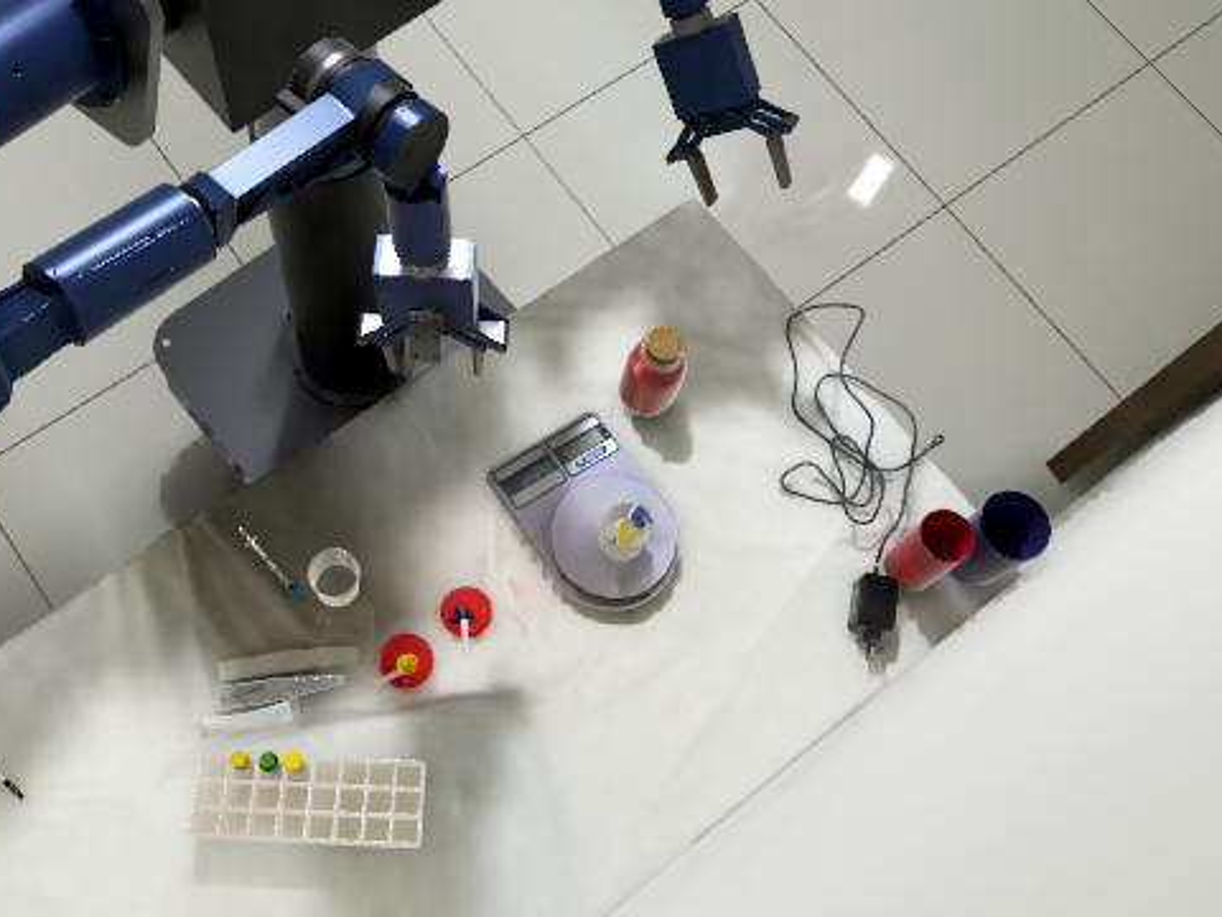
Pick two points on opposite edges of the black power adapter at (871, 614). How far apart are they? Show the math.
Real size ≈ 10.4 cm
Edge pixels: (866, 659), (878, 568)
Size in the image = √((878 − 866)² + (659 − 568)²) = 92 px
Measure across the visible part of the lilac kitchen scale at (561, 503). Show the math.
Real size ≈ 22.9 cm
Edge pixels: (539, 439), (649, 598)
Size in the image = √((649 − 539)² + (598 − 439)²) = 193 px
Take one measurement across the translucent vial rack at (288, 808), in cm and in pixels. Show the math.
Real size ≈ 23.6 cm
Edge pixels: (193, 794), (422, 804)
Size in the image = √((422 − 193)² + (804 − 794)²) = 229 px
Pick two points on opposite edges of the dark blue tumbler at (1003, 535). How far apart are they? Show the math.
Real size ≈ 13.3 cm
Edge pixels: (959, 580), (1038, 501)
Size in the image = √((1038 − 959)² + (580 − 501)²) = 112 px
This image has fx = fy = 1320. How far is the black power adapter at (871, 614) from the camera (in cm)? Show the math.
Distance = focal length × real size ÷ size in the image = 1320 × 10.4 ÷ 92 = 149.2 cm
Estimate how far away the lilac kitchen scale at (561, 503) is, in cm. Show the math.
Distance = focal length × real size ÷ size in the image = 1320 × 22.9 ÷ 193 = 156.6 cm
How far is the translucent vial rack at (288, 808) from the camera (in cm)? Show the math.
Distance = focal length × real size ÷ size in the image = 1320 × 23.6 ÷ 229 = 136.0 cm
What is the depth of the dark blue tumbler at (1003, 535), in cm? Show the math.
Distance = focal length × real size ÷ size in the image = 1320 × 13.3 ÷ 112 = 156.8 cm
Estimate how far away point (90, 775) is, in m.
1.40
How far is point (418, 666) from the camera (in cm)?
147.1
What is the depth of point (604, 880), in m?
1.41
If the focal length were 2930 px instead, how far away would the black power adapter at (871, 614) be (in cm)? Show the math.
Distance = focal length × real size ÷ size in the image = 2930 × 10.4 ÷ 92 = 331.2 cm
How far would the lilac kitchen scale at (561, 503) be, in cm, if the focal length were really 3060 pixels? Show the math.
Distance = focal length × real size ÷ size in the image = 3060 × 22.9 ÷ 193 = 363.1 cm
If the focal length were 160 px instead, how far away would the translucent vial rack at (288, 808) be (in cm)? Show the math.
Distance = focal length × real size ÷ size in the image = 160 × 23.6 ÷ 229 = 16.5 cm
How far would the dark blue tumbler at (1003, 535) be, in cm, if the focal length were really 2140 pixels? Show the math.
Distance = focal length × real size ÷ size in the image = 2140 × 13.3 ÷ 112 = 254.1 cm
